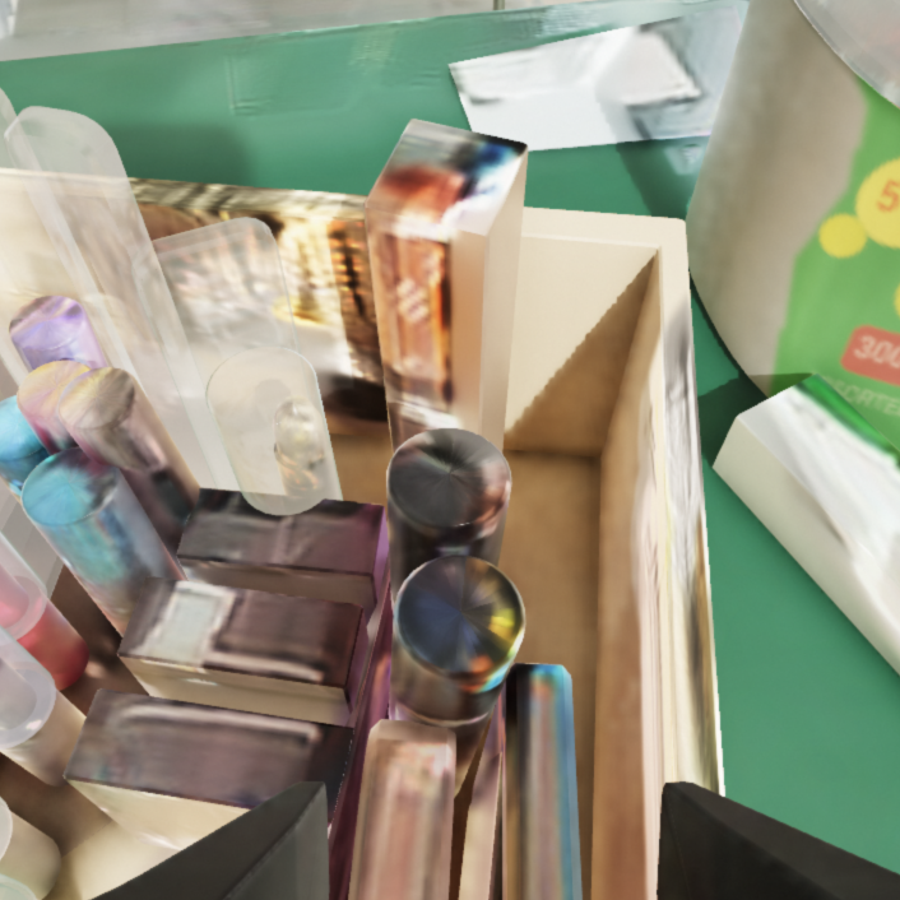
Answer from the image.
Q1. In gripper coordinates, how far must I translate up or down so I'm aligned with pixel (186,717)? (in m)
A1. Shift 0.025 meters down.

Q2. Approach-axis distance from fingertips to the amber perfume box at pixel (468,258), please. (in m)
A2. Roughly 0.074 meters.

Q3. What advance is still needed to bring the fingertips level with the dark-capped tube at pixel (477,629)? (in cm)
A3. Approx. 3.7 centimeters.

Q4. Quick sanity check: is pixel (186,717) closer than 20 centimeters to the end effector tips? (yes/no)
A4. yes

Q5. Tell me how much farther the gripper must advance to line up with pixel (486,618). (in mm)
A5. That'd be 38 millimeters.

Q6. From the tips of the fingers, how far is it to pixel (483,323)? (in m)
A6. It's 0.097 meters.

